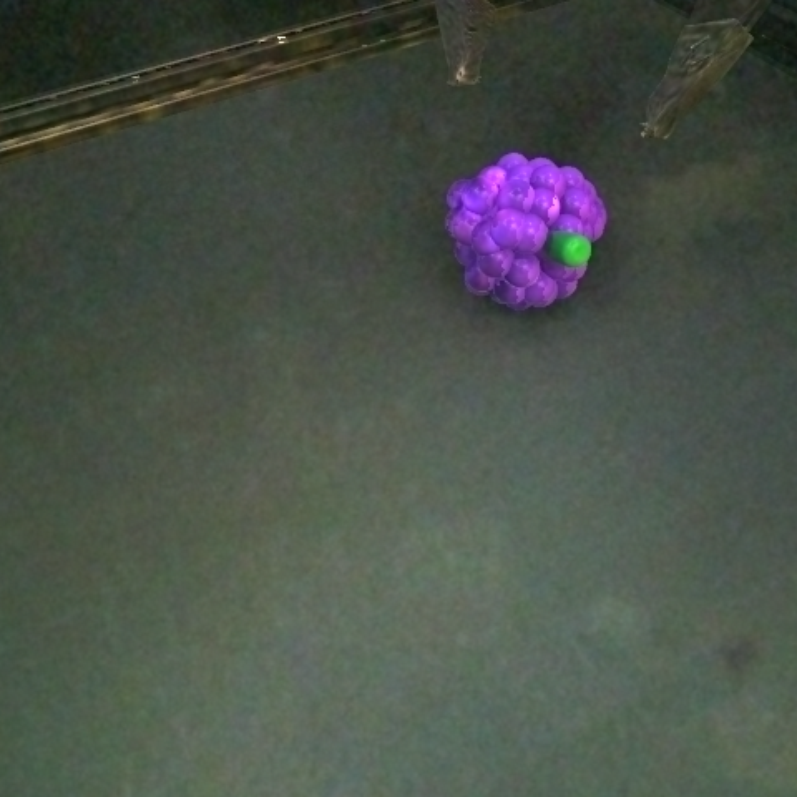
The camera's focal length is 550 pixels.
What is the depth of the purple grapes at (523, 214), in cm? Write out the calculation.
Physical size ~ 4.7 cm
Edge pixels: (491, 298), (546, 158)
Apparent size = sqrt((546 - 491)**2 + (298 - 158)**2) = 150 px
Distance from the camera = focal length * physical size / apparent size = 550 * 4.7 / 150 = 17.2 cm
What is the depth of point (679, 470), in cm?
16.1
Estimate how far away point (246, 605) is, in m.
0.148
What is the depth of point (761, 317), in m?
0.192
